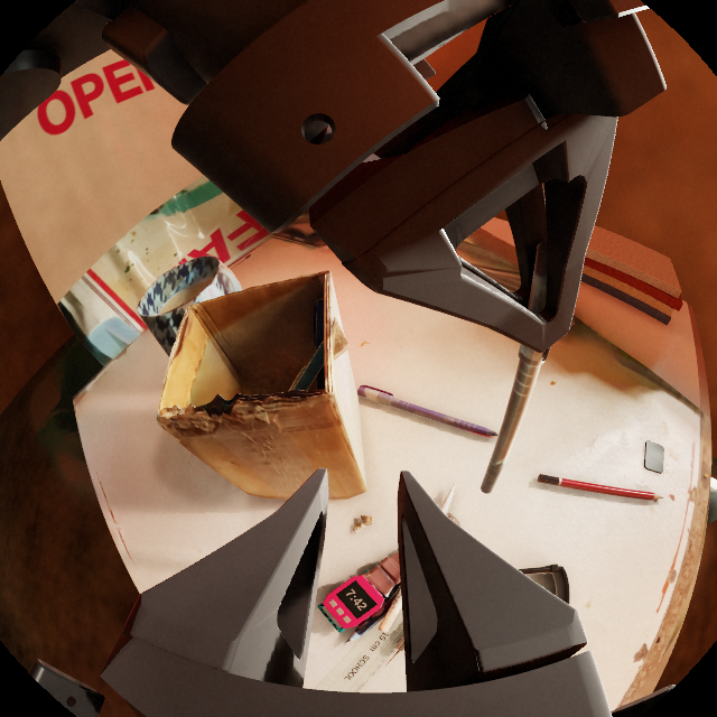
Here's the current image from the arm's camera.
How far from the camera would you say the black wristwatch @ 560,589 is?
Approximately 17.5 centimeters.
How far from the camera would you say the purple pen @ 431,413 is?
Approximately 31.4 centimeters.
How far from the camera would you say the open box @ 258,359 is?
Approximately 28.5 centimeters.
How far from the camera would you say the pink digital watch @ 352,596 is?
Approximately 20.2 centimeters.
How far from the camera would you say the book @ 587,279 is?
Approximately 42.8 centimeters.
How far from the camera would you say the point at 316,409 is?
Approximately 16.3 centimeters.
